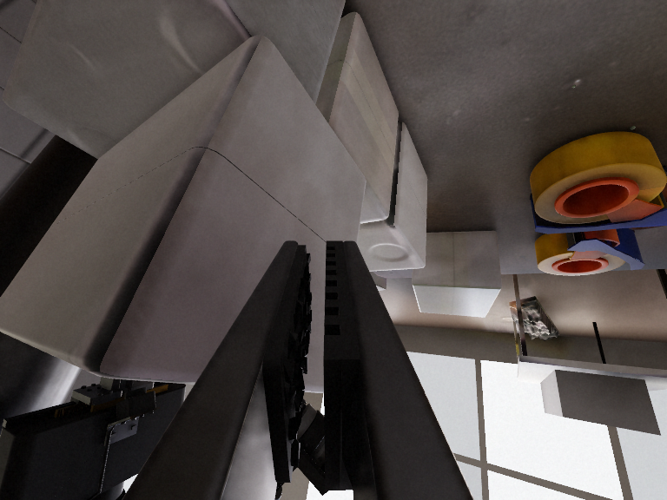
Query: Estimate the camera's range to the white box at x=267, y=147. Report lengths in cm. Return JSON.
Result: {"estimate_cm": 11.8}
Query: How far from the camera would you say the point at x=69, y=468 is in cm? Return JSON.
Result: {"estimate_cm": 22.7}
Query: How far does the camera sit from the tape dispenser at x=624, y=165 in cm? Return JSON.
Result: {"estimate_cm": 27.7}
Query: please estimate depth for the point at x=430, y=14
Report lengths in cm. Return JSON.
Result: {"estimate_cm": 23.3}
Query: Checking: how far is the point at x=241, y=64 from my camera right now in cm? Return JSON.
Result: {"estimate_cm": 11.7}
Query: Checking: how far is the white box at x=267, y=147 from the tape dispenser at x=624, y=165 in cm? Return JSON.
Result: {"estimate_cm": 37.3}
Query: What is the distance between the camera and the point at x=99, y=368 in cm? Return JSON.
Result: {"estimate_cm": 6.6}
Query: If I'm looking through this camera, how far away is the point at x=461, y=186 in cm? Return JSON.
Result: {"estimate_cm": 41.7}
